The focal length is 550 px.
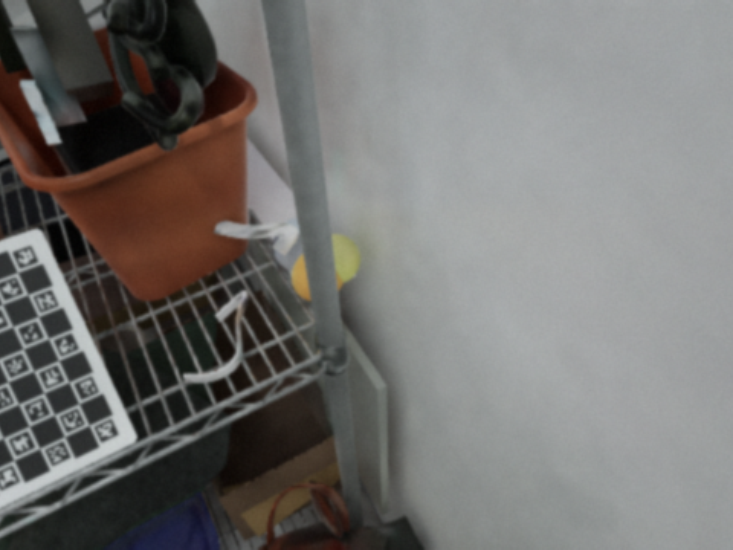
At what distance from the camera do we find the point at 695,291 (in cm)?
23.4

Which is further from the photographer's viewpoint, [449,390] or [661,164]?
[449,390]

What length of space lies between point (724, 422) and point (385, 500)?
665 mm

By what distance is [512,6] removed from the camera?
26.4 cm

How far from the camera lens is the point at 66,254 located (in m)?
1.099

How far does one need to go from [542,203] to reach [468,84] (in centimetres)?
8.2

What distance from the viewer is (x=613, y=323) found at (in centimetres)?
28.5

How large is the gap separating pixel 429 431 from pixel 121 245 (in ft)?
1.244

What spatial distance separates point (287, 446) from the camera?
107.9cm

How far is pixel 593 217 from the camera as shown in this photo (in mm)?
270

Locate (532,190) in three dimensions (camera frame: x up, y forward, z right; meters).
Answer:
(0.046, 0.302, 0.090)

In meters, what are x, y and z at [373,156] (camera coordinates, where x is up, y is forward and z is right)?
(0.102, 0.473, 0.006)

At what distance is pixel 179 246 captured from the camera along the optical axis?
541mm

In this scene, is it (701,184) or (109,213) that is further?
(109,213)

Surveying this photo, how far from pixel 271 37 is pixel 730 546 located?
35.8 cm

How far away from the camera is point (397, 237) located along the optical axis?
1.614 ft

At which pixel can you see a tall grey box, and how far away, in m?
[69,22], 0.489 m

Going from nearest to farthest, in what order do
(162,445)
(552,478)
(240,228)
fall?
(552,478), (240,228), (162,445)
